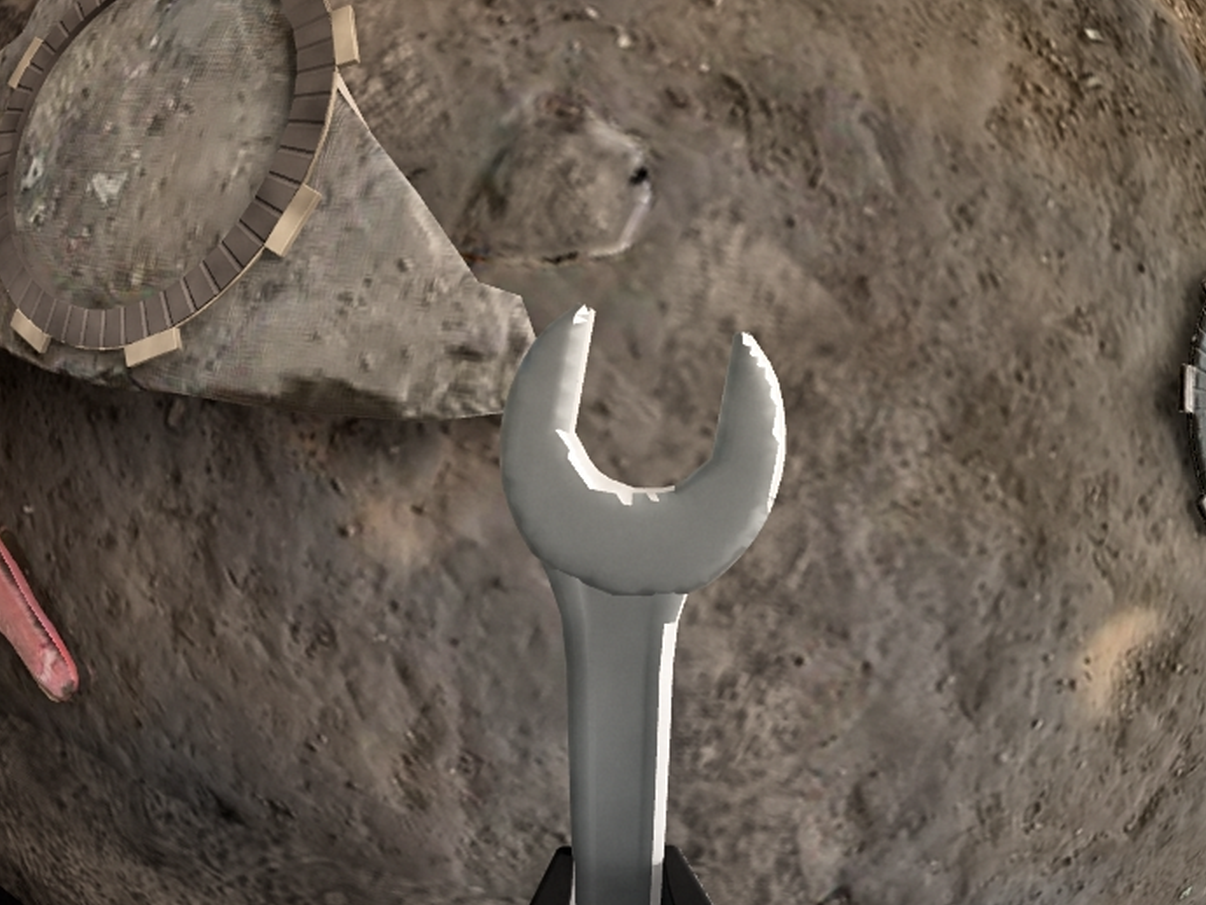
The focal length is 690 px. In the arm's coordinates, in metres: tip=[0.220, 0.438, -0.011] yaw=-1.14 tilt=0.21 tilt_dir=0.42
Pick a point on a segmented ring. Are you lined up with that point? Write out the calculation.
Segmented ring: at (280, 229)
Where the gripper would land: (610, 700)
Error right in the picture ≈ -0.072 m
Error up in the picture ≈ 0.127 m
Picture right, in the arm's axes = (cos(yaw), sin(yaw)) = (cos(-1.14), sin(-1.14)) = (0.418, -0.909)
Picture up, in the arm's axes = (-sin(yaw), cos(yaw)) = (0.909, 0.418)
Move = error right * picture right + error up * picture up = -0.072 * (0.418, -0.909) + 0.127 * (0.909, 0.418) = (0.085, 0.119) m
New position = tip + move = (0.220, 0.438) + (0.085, 0.119) = (0.305, 0.557) m
Distance to move = sqrt(0.085^2 + 0.119^2) = 0.146 m
Lined up (within 0.02 m)? 0.146 >= 0.02, so no
